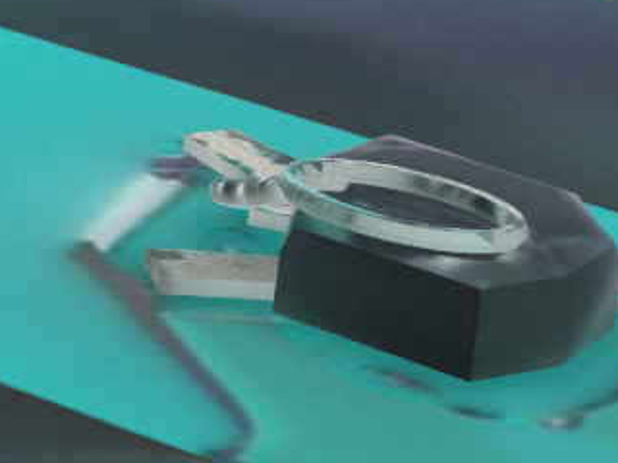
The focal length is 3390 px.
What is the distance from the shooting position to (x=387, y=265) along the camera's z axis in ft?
1.171

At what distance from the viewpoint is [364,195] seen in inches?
14.66

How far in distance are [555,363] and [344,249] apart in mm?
25

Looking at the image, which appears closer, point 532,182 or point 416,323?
point 416,323

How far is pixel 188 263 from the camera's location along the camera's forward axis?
36.9 centimetres

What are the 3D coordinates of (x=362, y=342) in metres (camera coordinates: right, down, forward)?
(0.006, 0.012, 0.360)

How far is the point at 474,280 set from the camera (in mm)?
353

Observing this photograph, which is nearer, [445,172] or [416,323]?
[416,323]

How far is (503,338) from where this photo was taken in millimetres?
354

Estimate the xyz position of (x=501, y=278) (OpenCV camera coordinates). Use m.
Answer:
(0.020, 0.005, 0.354)

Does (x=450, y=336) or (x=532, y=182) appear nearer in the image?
(x=450, y=336)

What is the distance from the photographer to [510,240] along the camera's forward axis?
14.02 inches

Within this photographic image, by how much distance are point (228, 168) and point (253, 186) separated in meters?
0.020

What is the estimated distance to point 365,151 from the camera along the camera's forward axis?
388 mm

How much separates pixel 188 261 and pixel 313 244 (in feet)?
0.053

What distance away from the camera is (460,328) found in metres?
0.353
